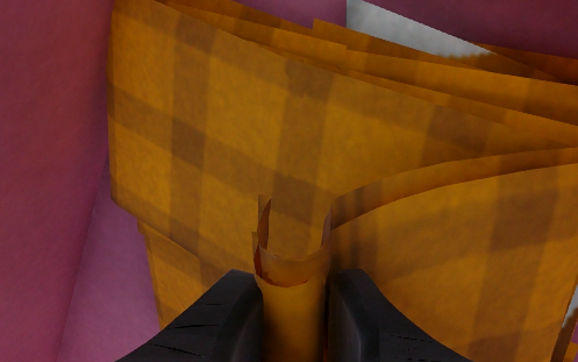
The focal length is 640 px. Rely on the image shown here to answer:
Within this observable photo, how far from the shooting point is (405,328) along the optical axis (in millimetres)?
86

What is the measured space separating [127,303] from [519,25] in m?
0.211

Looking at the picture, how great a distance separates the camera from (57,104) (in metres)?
0.196

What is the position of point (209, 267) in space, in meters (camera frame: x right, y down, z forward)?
(-0.028, 0.031, 0.227)

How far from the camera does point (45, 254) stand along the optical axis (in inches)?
10.00

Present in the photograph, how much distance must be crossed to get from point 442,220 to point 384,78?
0.051 meters

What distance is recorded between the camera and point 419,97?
0.154 meters

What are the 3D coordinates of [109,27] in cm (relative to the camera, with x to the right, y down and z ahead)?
(-5.6, -4.8, 19.7)

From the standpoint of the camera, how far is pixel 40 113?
0.625ft

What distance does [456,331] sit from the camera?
0.146 metres

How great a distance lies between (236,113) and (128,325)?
0.162m

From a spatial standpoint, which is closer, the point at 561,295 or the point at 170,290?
the point at 561,295

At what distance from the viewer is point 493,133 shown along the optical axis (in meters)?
0.144

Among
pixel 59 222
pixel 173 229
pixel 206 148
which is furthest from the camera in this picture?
pixel 59 222

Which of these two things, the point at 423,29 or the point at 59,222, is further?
the point at 59,222

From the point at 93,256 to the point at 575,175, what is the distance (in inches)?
8.58

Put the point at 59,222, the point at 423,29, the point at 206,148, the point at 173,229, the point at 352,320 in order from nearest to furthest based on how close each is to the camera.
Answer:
the point at 352,320, the point at 423,29, the point at 206,148, the point at 173,229, the point at 59,222

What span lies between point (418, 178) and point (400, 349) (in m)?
0.051

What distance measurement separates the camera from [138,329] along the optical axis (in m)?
0.300

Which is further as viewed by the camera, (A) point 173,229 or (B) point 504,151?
(A) point 173,229

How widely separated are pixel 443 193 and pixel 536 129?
0.114 feet

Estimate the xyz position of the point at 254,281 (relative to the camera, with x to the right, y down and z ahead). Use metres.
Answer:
(-0.006, 0.017, 0.106)

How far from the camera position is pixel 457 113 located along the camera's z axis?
14.7 cm
